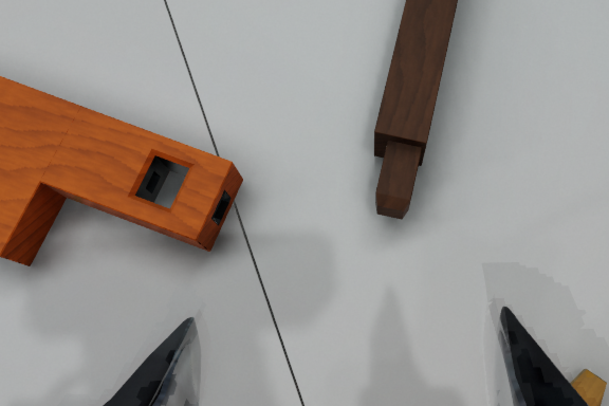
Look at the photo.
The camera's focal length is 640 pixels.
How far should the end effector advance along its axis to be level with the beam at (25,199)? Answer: 65 millimetres
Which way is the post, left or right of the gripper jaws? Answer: right
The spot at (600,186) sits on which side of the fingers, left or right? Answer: right
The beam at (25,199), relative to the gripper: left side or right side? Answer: left
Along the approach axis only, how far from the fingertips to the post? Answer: 109 millimetres
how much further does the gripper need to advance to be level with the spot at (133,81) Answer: 109 millimetres
